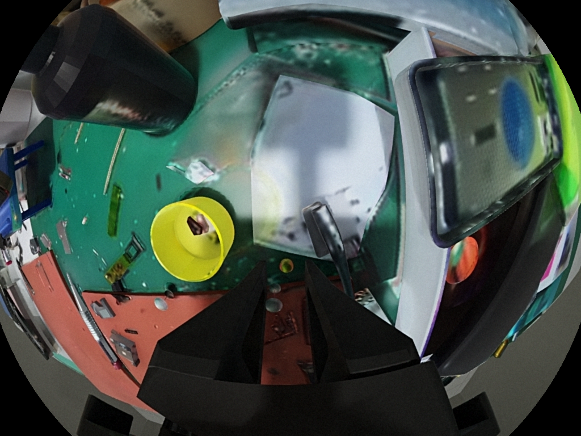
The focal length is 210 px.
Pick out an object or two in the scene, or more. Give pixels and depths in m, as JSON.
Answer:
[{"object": "small yellow container", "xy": [169, 247], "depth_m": 0.105}, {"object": "silver screwdriver", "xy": [85, 311], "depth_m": 0.131}, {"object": "black bottle", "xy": [123, 92], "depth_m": 0.048}]

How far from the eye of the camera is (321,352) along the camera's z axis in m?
0.08

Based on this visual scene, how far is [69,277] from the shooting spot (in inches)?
4.87

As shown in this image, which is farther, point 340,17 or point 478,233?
point 478,233

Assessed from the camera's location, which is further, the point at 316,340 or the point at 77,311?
the point at 77,311

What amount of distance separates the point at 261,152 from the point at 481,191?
10.9 cm

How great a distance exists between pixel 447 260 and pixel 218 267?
10.8 cm

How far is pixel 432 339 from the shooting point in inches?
4.33

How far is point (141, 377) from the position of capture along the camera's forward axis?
6.05 inches

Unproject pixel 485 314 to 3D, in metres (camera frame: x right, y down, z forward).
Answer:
(0.117, 0.057, 0.079)

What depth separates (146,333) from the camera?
0.13m

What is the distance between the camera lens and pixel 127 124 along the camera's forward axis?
0.07 m

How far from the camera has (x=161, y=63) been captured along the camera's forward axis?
5.8 cm

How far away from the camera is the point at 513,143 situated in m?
0.06

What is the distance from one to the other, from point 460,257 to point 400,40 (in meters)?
0.14

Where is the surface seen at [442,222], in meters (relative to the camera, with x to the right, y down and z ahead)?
(0.061, 0.002, 0.070)

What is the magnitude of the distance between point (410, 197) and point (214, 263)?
0.12 m

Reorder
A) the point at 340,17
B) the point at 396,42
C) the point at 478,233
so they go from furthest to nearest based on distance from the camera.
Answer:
1. the point at 478,233
2. the point at 396,42
3. the point at 340,17
